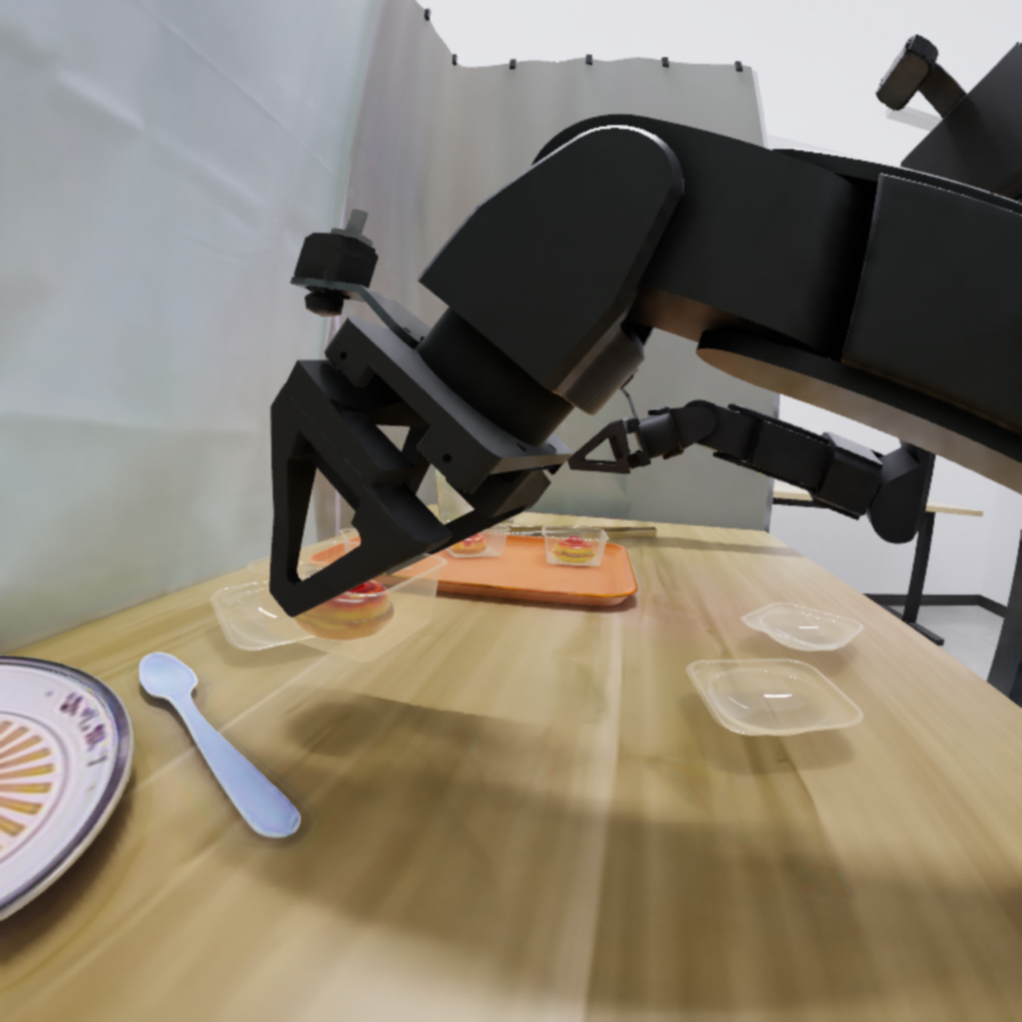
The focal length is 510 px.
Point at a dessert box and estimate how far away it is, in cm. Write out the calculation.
Position in the image: (560, 551)
Opposite edges: (545, 544), (604, 547)
Apparent size = √((604 - 545)² + (547 - 544)²) = 59 px
Real size ≈ 5.9 cm
Depth = focal length · real size / apparent size = 510 · 5.9 / 59 = 51.0 cm
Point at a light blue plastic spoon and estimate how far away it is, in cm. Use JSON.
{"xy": [246, 784], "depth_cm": 15.0}
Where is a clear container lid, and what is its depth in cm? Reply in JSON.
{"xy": [743, 693], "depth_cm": 23.9}
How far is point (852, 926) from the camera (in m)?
0.091
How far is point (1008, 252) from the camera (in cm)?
7.5
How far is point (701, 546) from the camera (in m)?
0.663
